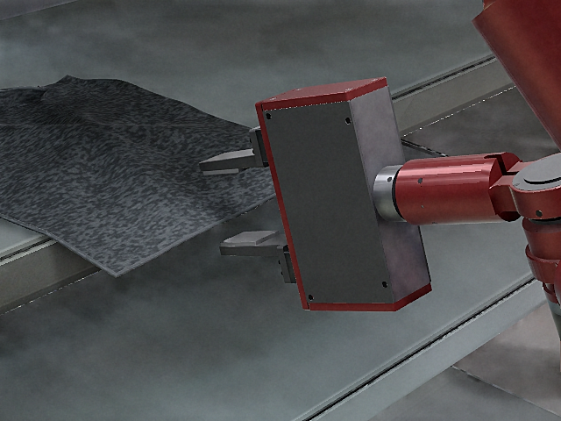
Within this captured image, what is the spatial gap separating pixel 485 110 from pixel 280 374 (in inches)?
31.82

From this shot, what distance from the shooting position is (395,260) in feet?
3.191

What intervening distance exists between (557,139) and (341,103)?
323mm

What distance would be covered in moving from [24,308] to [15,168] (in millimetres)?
469

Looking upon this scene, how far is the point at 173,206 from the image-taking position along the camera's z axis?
1.065 metres

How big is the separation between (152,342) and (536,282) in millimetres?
457

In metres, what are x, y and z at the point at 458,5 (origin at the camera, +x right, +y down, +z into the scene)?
(0.191, -0.220, 1.582)

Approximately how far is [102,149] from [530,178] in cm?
37.3

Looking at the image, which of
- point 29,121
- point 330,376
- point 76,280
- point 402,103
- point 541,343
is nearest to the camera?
point 76,280

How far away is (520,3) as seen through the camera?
61.0cm

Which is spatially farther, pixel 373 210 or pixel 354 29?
pixel 354 29

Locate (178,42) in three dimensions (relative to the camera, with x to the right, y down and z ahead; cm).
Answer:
(-9.8, -16.1, 141.7)

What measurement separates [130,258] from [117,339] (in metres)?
0.501

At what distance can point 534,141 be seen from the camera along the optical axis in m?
2.043

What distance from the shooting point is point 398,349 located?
4.953ft

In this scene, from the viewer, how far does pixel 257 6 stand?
1535 millimetres

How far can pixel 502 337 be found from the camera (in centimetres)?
216.0

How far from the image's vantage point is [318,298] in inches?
39.89

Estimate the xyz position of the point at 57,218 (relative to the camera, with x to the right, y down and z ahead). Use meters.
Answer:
(-0.157, 0.006, 1.035)

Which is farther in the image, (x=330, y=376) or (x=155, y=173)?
(x=330, y=376)

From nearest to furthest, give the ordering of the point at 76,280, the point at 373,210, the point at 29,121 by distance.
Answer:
the point at 373,210 → the point at 76,280 → the point at 29,121

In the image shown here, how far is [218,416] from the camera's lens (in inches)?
54.29
